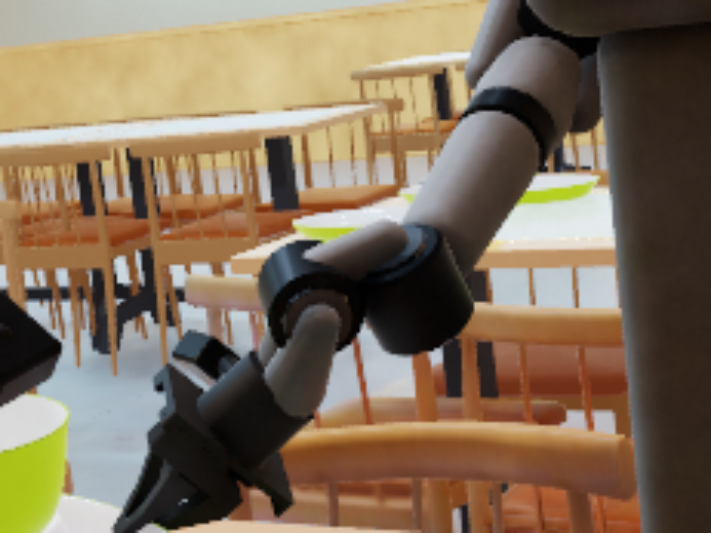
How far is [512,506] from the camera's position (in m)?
2.267

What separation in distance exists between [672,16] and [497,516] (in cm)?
86.2

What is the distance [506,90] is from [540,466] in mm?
473

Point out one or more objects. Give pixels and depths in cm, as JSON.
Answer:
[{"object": "wooden chair", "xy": [490, 451], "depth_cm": 150.6}]

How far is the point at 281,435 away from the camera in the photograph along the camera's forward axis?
100.9cm

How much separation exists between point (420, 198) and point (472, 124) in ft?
0.241

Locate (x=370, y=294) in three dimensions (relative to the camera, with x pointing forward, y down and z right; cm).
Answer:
(98.0, 1.6, 0.9)

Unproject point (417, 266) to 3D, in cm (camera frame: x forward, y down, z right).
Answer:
(97.4, 0.0, 3.5)

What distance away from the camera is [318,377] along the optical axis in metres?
0.985

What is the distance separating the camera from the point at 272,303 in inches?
38.25

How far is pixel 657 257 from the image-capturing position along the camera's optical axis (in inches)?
29.86

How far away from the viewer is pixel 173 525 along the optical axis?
1.026m

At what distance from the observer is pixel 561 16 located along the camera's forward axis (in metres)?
0.749

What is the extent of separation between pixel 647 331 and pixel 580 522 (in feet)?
2.351

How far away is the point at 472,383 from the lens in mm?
2235
